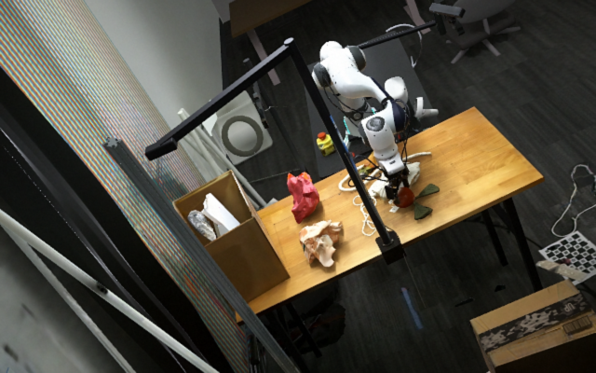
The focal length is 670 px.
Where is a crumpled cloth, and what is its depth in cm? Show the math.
Pixel: (324, 238)
Edge pixels: (313, 260), (322, 221)
Apparent size = sqrt((322 - 313)**2 + (260 - 221)**2) = 40 px
Actual size ~ 15.1 cm
Distance = focal length * actual size / apparent size = 670 * 15.1 / 40 = 252.9 cm
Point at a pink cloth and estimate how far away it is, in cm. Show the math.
Pixel: (299, 191)
Edge pixels: (300, 174), (307, 216)
Apparent size = sqrt((307 - 300)**2 + (216 - 174)**2) = 43 px
Actual size ~ 17.1 cm
Distance = focal length * actual size / apparent size = 670 * 17.1 / 43 = 266.4 cm
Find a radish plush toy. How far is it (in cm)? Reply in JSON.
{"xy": [421, 213], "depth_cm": 244.7}
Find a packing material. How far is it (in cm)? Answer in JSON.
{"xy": [228, 220], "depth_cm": 258.1}
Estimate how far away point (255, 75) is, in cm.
192.1
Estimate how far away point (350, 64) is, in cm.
254.9
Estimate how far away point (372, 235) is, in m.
2.497
